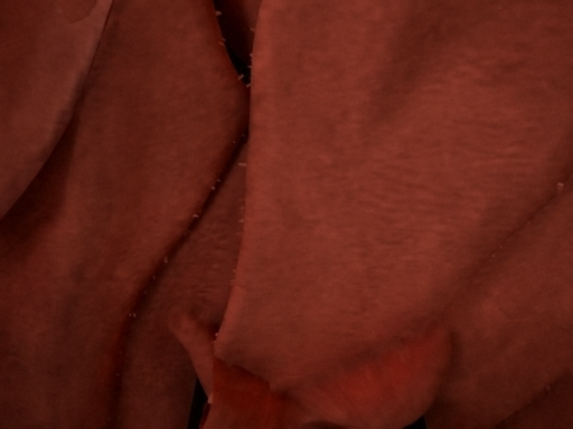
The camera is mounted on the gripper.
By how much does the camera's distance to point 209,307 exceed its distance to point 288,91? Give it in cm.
2.7 cm
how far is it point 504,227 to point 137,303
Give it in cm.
7.8 cm
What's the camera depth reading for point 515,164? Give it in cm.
7.8 cm
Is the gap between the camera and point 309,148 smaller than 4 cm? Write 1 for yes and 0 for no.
0
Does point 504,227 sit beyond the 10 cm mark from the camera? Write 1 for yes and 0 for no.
0
